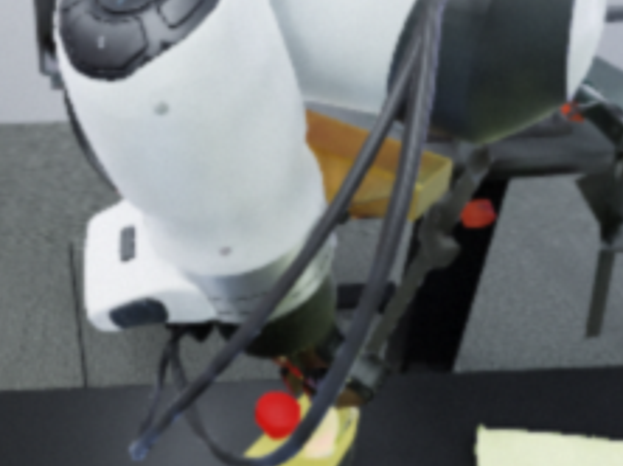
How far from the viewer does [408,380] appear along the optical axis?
2.267ft

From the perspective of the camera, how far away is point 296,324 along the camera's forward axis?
37.8cm

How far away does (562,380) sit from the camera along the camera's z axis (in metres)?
0.72

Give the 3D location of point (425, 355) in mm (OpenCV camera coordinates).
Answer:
(144, 164, 1053)

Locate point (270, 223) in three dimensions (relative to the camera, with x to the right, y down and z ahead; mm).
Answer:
(-18, -4, 304)

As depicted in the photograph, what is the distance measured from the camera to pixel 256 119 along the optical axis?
0.845 ft

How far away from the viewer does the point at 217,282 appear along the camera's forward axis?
1.058ft

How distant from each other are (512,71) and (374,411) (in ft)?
1.44

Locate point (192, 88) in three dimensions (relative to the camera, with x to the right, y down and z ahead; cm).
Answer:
(-4.0, -4.8, 23.4)

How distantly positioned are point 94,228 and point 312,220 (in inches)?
5.01

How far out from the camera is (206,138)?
24.9cm

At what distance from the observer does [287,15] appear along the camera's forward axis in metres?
0.29

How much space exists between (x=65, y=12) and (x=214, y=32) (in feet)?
0.19

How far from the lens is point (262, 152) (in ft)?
0.88

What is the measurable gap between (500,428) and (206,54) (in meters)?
0.52

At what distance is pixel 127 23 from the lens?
228mm

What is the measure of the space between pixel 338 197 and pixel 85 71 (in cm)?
9.7
